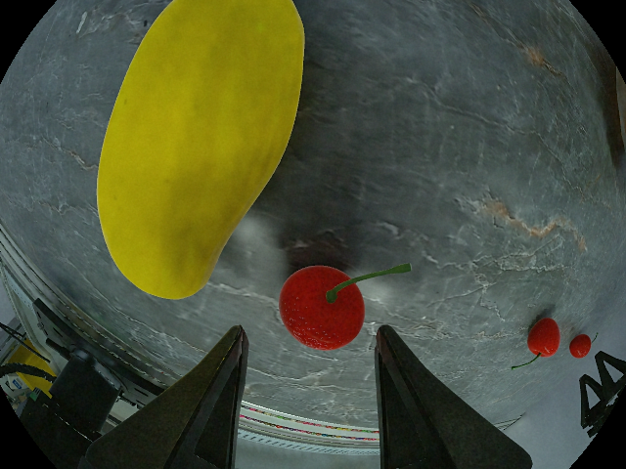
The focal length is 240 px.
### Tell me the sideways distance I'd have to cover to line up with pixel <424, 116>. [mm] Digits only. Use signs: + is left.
-50

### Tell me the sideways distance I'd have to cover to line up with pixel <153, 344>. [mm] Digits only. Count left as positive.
129

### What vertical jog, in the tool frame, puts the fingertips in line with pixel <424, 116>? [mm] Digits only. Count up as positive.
89

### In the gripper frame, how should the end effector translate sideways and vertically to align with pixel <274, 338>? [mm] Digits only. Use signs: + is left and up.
(22, -39)

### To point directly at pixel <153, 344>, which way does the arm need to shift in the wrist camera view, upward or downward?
down

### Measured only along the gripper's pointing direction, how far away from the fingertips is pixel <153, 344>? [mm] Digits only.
29

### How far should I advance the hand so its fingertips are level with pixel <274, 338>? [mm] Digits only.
31

